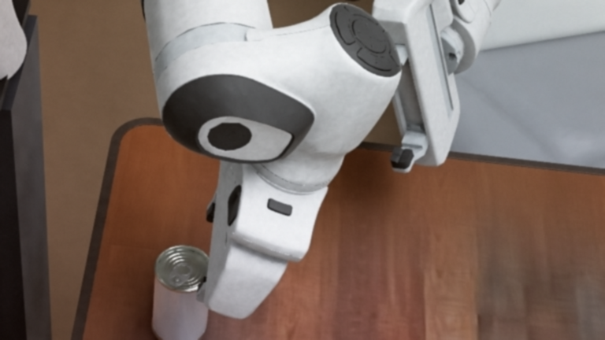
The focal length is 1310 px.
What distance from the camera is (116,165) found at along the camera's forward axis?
1.389 m

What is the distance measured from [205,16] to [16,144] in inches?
16.78

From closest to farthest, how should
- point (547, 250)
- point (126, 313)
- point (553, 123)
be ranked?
1. point (126, 313)
2. point (547, 250)
3. point (553, 123)

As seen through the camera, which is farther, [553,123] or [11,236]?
[553,123]

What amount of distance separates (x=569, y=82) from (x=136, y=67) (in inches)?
35.01

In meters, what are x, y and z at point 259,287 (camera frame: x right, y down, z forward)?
(-0.034, 0.094, 1.046)

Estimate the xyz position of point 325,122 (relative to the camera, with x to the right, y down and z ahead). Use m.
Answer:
(0.017, -0.036, 0.981)

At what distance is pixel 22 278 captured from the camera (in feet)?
4.775

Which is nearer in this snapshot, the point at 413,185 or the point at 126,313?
the point at 126,313

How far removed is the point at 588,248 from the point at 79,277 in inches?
41.83

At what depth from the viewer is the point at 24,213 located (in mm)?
1420

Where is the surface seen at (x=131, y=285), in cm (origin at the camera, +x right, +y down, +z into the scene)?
(-16.7, 11.3, 128.6)

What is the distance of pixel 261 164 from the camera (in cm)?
102.9

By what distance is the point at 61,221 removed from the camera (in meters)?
2.277

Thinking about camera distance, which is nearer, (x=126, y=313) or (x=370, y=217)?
(x=126, y=313)

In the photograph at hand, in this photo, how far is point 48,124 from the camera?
2.428 metres

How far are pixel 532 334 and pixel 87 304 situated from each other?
43.7 cm

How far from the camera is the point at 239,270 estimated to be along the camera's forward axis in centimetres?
103.4

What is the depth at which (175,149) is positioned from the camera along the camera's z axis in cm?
141.5

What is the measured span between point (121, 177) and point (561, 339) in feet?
1.578

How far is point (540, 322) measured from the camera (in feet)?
4.307

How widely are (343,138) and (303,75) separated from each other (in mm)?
71

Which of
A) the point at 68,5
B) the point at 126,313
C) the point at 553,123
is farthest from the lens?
the point at 68,5
